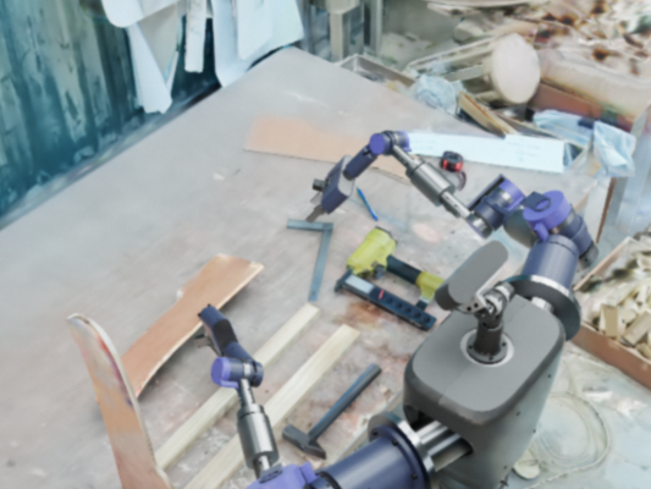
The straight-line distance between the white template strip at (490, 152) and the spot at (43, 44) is 1.4m.
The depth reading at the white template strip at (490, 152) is 3.0m.
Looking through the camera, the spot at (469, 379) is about 1.6m away.
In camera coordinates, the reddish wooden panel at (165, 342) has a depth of 2.4m.
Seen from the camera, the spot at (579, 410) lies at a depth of 3.3m.
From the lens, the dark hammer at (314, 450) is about 2.2m away.
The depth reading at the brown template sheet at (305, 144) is 3.1m.
